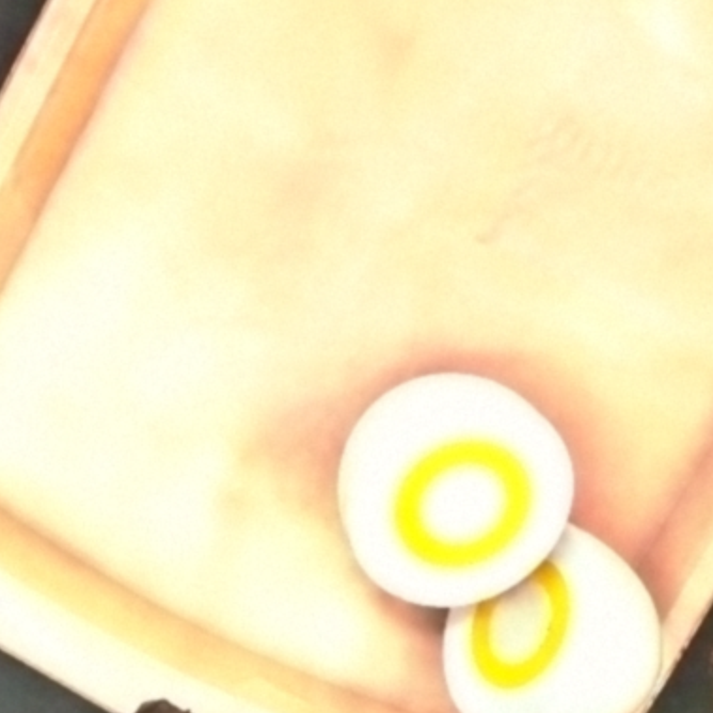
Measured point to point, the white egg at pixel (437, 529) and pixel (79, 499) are 66 millimetres apart.
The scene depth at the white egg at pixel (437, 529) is 193 millimetres.
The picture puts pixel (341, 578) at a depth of 220 millimetres.
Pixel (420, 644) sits 223 millimetres from the camera.
